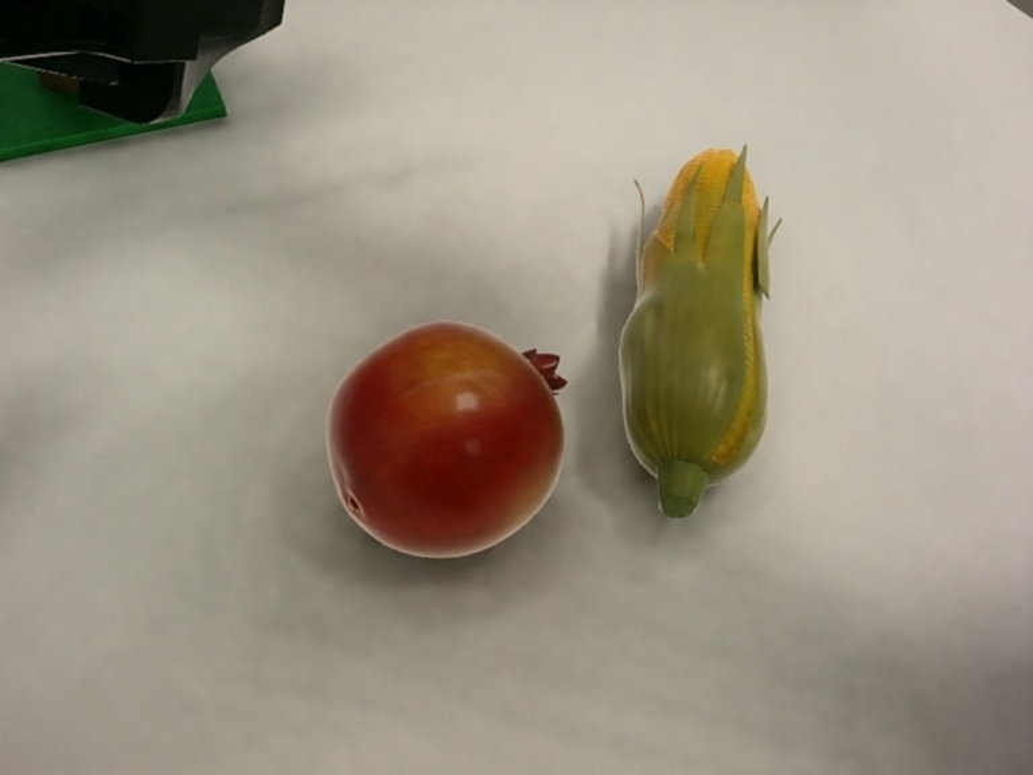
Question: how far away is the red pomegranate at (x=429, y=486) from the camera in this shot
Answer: 13.6in.

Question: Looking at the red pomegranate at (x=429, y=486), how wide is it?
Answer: 3.0in.

